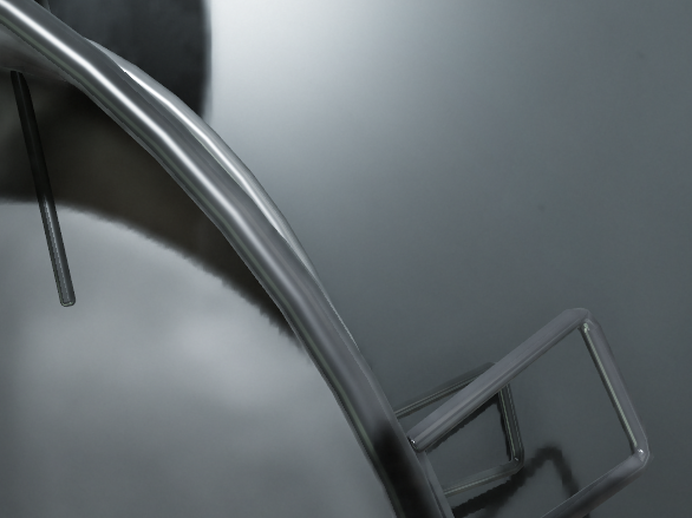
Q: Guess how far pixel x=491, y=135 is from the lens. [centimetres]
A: 20.8 cm
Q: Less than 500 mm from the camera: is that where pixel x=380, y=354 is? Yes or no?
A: yes
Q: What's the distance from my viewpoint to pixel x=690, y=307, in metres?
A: 0.206 m
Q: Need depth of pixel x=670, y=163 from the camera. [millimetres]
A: 206 mm
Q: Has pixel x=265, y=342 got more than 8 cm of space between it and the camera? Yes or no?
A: yes
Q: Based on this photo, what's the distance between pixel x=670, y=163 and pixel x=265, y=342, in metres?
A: 0.126 m
